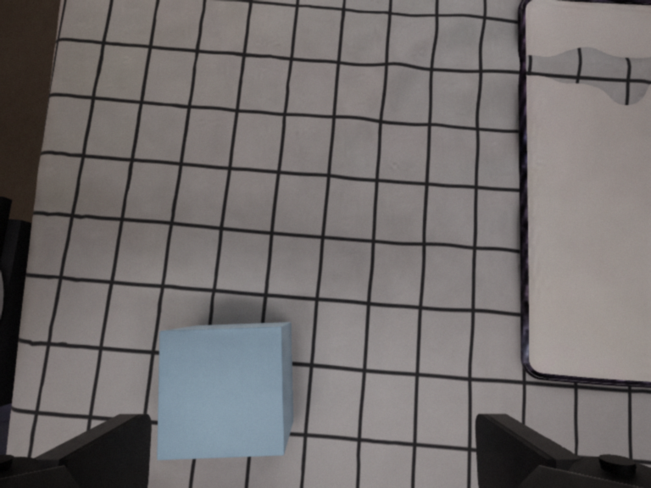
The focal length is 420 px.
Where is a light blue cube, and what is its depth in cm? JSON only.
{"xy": [236, 368], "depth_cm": 23.8}
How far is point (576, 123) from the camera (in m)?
0.33
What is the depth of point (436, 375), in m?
0.31
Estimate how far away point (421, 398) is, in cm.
30.3
